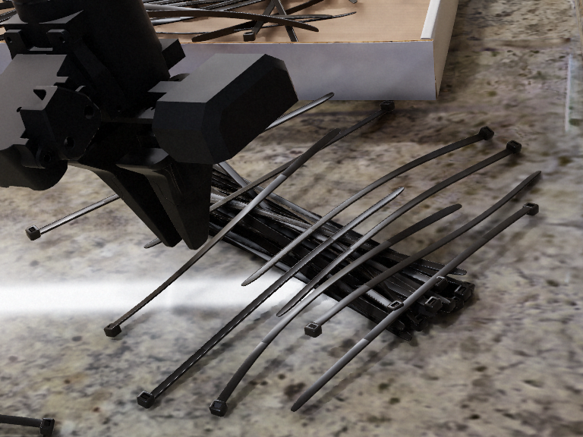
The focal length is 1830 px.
Could you work out the distance between the zip tie near [306, 156] and the point at [573, 36]?
Around 0.220 meters

distance camera the point at [335, 281]
Around 0.909 meters

Checking: how far is the point at [485, 385] from my camera right now?
Around 0.856 meters

does the camera sit more than 2.2 meters from the point at [573, 36]
No

From this vantage point, how far off is the point at [225, 169]?
Around 1.008 meters

